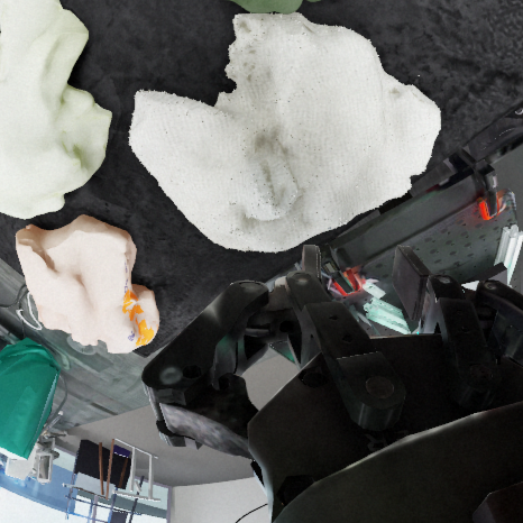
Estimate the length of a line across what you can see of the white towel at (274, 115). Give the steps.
True size ≈ 17.7 cm
Edge pixels: (230, 58), (353, 217)
Size in pixels = √((353 - 230)² + (217 - 58)²) = 201 px
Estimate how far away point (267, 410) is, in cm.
6.9
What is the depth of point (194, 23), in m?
0.243
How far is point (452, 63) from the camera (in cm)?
27.9
